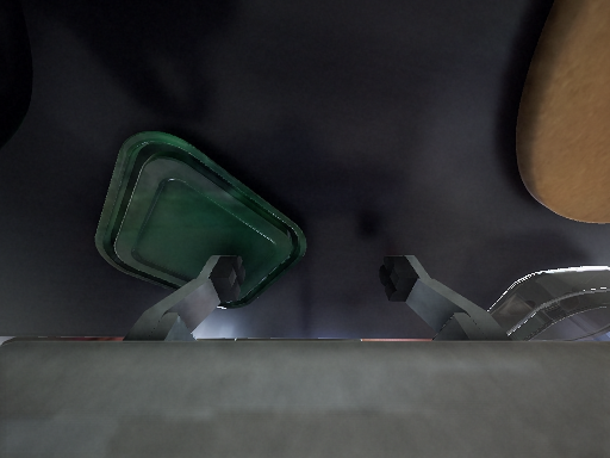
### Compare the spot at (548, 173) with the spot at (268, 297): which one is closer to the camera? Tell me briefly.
The closer one is the spot at (548, 173).

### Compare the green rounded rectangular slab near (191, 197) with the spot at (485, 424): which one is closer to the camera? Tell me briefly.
The closer one is the spot at (485, 424).

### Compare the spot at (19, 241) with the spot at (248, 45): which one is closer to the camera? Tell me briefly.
The closer one is the spot at (248, 45).

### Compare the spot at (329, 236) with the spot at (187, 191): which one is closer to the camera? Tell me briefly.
The closer one is the spot at (187, 191).

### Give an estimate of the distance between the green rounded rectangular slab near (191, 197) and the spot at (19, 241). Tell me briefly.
0.105 m

